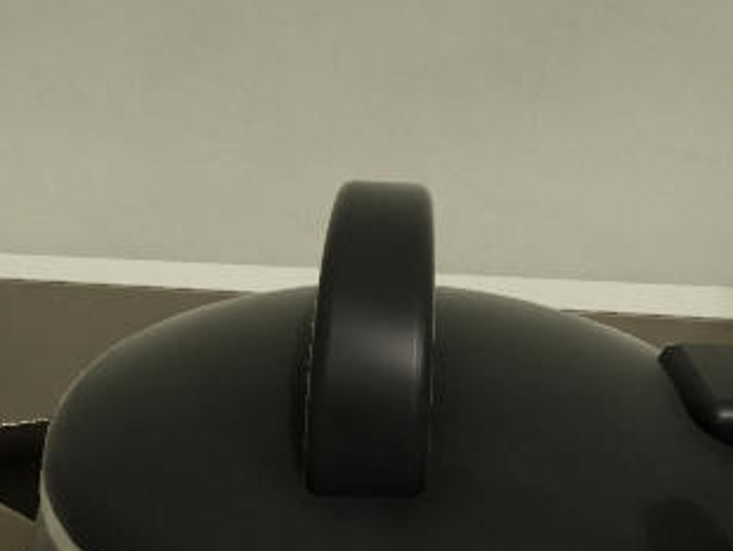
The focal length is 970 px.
est. distance the surface at (417, 379) to the surface at (206, 452) = 2.6 centimeters
depth at the surface at (206, 452) = 10.9 centimeters
depth at the surface at (161, 374) = 12.6 centimeters
the surface at (147, 268) depth value = 30.2 centimeters
camera depth of the surface at (417, 379) = 10.0 centimeters
the surface at (192, 537) depth estimate = 9.9 centimeters
camera depth of the surface at (367, 29) = 28.4 centimeters
the surface at (398, 43) distance from viewpoint = 28.5 centimeters
